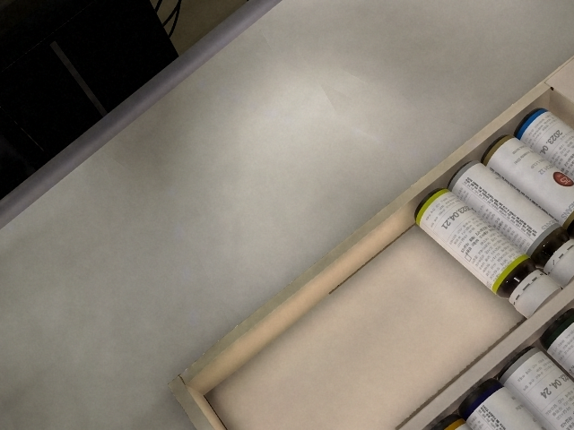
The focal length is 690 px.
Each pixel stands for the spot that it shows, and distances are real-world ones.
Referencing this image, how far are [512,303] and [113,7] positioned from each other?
1.332 feet

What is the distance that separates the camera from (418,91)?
0.415 metres

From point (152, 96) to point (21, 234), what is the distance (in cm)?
12.3

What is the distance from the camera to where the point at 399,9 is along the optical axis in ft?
1.472

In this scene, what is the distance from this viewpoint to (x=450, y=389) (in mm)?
303

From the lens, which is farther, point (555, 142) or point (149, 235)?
point (149, 235)

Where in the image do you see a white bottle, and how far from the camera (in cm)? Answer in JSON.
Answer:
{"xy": [504, 265], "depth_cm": 32.4}

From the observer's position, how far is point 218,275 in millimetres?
387

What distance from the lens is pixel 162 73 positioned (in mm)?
480

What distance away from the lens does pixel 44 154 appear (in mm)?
927

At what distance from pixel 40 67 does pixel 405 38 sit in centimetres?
58.4

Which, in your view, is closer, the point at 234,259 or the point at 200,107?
the point at 234,259

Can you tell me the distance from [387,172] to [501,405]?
0.149 m

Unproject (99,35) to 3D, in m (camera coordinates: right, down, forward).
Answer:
(-0.156, -0.149, 0.573)

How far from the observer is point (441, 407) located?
0.301 m

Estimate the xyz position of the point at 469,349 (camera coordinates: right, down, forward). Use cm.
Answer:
(8.9, 6.6, 33.4)

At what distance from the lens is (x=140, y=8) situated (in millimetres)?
585

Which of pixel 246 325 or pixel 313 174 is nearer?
pixel 246 325
